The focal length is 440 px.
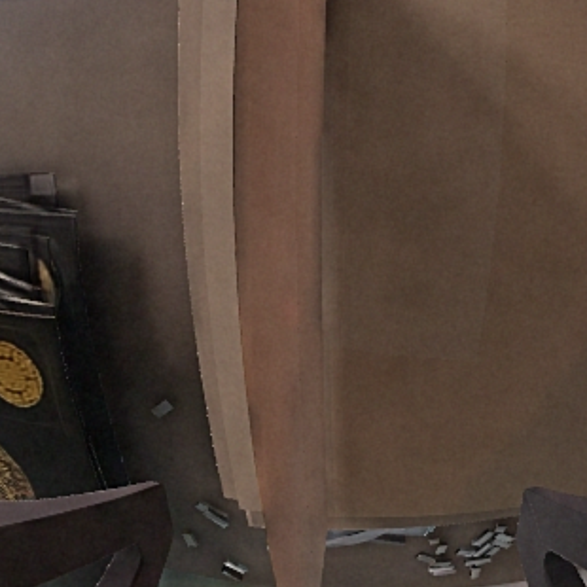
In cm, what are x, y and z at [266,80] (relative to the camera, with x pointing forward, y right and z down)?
(8.1, -0.6, -4.2)

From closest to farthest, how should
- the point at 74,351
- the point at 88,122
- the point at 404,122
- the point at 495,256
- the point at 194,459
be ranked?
the point at 404,122
the point at 495,256
the point at 88,122
the point at 74,351
the point at 194,459

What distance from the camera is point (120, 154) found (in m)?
0.277

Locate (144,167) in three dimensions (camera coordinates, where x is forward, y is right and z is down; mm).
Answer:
(278, -102, -80)

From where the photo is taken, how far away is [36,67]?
0.856ft

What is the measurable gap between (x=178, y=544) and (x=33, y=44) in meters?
0.488

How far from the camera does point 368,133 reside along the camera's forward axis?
208mm

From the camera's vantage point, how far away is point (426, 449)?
28.2 centimetres

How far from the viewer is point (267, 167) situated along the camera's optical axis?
9.1 cm

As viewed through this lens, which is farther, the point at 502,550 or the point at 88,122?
the point at 502,550

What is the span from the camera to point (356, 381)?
0.871ft

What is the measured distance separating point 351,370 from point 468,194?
0.404 ft

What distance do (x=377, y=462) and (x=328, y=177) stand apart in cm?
19.6

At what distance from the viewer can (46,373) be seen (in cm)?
27.2

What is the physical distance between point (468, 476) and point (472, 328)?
126 millimetres

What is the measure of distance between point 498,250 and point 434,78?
0.329 feet

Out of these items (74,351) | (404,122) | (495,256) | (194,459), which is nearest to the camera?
(404,122)

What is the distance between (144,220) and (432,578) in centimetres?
46.2

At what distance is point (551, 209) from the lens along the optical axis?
21.1 cm

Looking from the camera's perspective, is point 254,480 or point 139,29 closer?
point 139,29

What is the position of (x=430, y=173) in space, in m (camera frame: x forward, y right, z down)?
(0.212, 0.070, -0.061)

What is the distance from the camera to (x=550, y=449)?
10.82 inches

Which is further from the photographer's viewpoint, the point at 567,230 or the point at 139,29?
the point at 139,29
